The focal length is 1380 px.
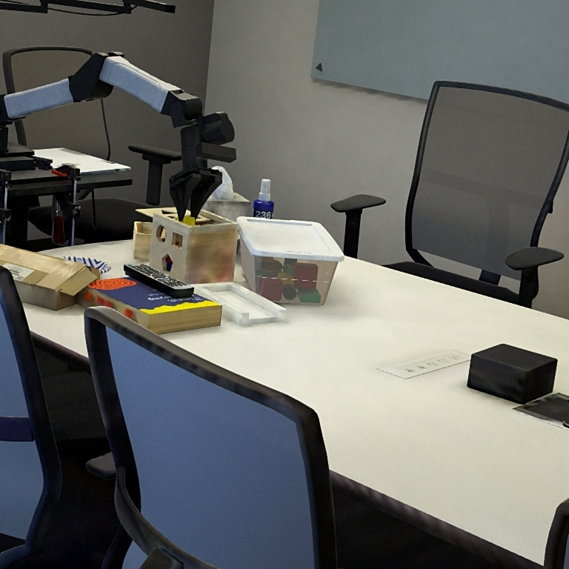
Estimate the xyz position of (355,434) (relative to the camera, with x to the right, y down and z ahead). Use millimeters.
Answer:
(118, 247, 2272)

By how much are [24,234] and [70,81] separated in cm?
41.5

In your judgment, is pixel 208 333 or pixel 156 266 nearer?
pixel 208 333

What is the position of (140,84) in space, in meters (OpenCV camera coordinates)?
(-0.325, -0.452, 3.110)

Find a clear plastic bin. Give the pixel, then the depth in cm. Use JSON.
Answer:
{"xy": [315, 283], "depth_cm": 300.0}

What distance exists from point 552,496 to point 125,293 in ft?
3.444

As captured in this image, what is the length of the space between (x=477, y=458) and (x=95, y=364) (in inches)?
25.97

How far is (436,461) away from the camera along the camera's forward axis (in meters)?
2.193

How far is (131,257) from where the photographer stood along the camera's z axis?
3.274 meters

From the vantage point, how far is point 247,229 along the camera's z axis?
123.21 inches

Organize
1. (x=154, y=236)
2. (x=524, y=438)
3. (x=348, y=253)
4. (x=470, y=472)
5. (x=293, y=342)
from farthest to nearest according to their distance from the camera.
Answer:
(x=348, y=253) → (x=154, y=236) → (x=293, y=342) → (x=524, y=438) → (x=470, y=472)

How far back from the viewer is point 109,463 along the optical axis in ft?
7.461

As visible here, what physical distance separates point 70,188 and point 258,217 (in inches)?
18.02

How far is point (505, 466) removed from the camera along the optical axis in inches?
86.70

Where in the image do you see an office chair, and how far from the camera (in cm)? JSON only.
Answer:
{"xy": [493, 212], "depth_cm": 405.0}

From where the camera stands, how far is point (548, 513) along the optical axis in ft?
6.681

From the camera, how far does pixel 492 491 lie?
2094 mm

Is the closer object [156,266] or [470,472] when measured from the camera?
[470,472]

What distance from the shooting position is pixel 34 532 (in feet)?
7.302
